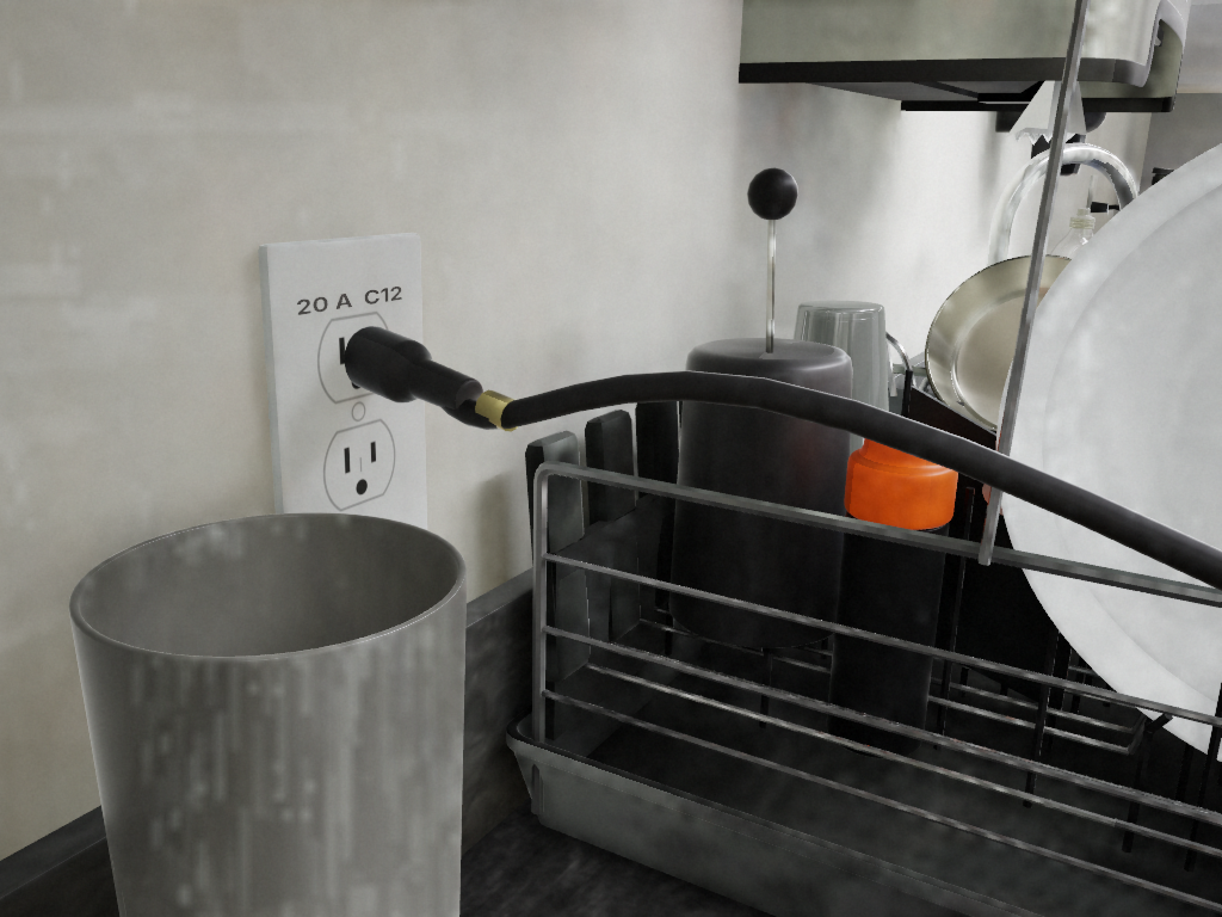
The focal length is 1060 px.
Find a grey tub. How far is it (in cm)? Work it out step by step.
Pixel: (229, 720)
Edge pixels: (85, 714), (464, 714)
Size in the image = 464 - 85 = 379 px
True size ≈ 7.8 cm
Distance from the camera = focal length × true size / size in the image = 1060 × 7.8 / 379 = 21.8 cm
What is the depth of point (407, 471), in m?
0.382
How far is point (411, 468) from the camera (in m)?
0.384
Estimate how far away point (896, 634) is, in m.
0.413
